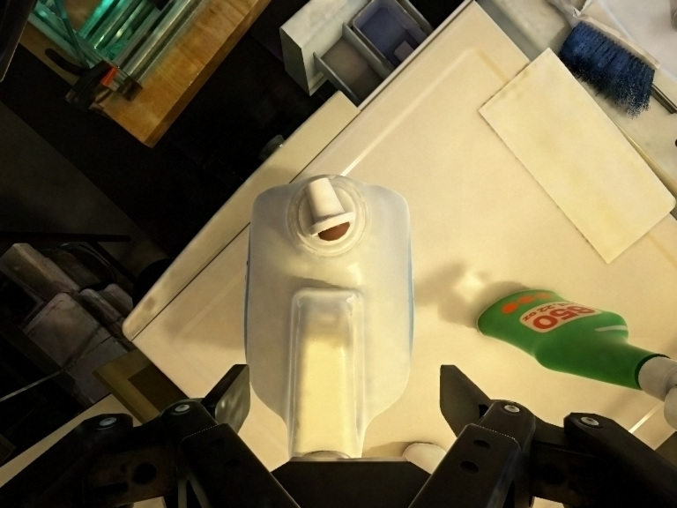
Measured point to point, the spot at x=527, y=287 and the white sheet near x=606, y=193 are 168 millimeters apart.
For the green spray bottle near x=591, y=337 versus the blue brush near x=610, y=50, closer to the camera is the green spray bottle.
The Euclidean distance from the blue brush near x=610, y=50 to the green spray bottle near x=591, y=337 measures 471 millimeters.
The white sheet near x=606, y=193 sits 432 millimeters from the camera.
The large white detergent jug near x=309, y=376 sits 183 millimeters from the camera.
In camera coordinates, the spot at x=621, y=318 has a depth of 324 millimeters.
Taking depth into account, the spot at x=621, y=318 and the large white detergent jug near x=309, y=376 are 345 millimeters apart.
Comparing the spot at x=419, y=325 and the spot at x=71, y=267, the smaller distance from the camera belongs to the spot at x=419, y=325.
